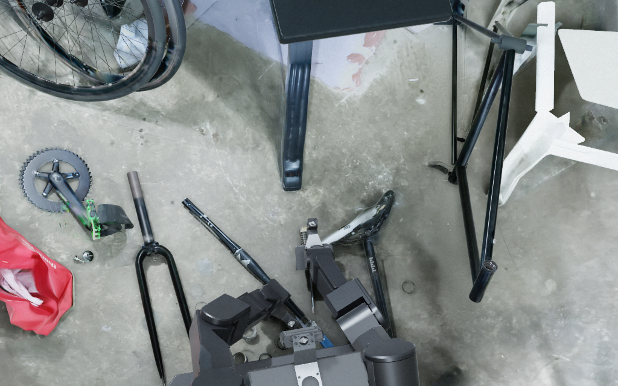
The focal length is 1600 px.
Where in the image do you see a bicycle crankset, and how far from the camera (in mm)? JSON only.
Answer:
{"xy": [106, 213], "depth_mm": 4281}

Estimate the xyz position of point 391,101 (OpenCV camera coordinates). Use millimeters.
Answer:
(240, -268, 4665)

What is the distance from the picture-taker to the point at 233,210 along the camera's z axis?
14.692ft

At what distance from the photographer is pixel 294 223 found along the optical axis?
448.7 centimetres

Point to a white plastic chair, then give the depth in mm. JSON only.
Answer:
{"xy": [536, 142], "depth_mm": 4285}

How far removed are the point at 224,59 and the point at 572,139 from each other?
3.470 feet

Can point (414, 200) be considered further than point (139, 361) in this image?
Yes

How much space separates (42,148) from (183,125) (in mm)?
400

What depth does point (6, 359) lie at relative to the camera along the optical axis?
166.96 inches

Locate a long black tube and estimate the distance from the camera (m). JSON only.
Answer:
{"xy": [260, 273], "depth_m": 4.391}

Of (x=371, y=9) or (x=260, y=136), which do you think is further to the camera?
(x=260, y=136)

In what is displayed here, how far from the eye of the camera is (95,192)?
4445mm

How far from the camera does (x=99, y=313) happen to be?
14.172 feet

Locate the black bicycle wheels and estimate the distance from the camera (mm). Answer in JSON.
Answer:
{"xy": [148, 59], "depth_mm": 4288}

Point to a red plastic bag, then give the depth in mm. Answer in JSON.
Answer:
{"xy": [35, 296], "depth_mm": 4233}

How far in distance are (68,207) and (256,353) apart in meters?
0.658

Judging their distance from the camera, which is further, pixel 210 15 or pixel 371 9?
pixel 210 15

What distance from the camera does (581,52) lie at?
4.313 metres

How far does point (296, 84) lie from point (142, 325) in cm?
77.3

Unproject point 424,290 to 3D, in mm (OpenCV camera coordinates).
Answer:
(322, 271, 4464)

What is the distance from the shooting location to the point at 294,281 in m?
4.425

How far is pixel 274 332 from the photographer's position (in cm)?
436.3
